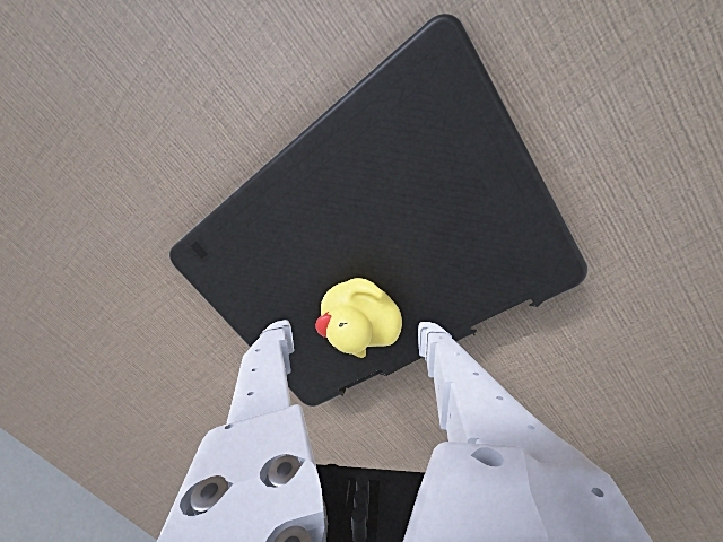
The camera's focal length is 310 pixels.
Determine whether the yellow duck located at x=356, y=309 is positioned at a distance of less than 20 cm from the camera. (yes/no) yes
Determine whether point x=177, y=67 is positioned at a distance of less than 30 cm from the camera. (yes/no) yes
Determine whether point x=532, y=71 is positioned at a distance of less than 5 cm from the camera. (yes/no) no
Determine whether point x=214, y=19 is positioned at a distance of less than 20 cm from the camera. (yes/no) yes
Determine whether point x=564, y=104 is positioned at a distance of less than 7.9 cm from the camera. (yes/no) no
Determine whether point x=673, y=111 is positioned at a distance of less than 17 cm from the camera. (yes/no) yes
